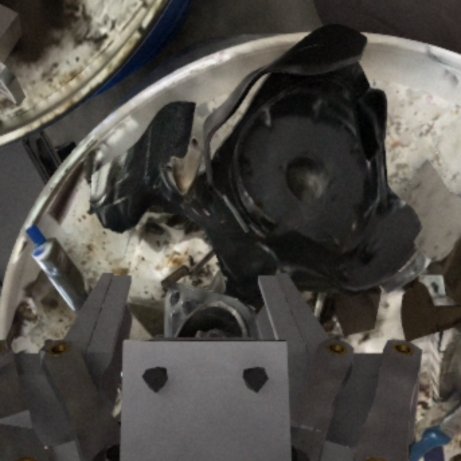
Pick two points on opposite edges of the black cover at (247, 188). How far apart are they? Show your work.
Physical span ≈ 21.8 cm
Edges: (105, 228), (385, 151)
Span in the image = √((385 − 105)² + (228 − 151)²) = 290 px
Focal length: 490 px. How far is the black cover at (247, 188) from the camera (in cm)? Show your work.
Distance from the camera = focal length × physical span ÷ span in the image = 490 × 21.8 ÷ 290 = 36.8 cm
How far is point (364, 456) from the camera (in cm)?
10.5
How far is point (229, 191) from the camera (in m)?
0.37
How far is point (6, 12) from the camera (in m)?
0.36
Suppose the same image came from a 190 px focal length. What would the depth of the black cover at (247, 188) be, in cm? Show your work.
Distance from the camera = focal length × physical span ÷ span in the image = 190 × 21.8 ÷ 290 = 14.3 cm
